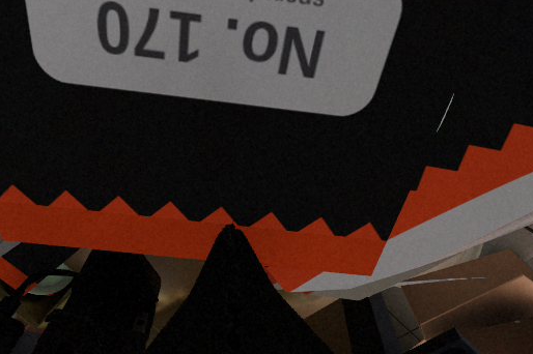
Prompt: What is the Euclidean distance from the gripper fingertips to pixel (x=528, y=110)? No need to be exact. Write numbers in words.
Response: Eighteen centimetres

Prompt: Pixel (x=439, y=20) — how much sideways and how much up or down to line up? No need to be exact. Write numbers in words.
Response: Right by seven centimetres, then up by six centimetres

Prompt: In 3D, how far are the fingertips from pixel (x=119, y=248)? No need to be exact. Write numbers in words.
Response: Eight centimetres

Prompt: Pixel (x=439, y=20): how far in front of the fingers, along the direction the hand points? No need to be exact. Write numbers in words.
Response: Four centimetres

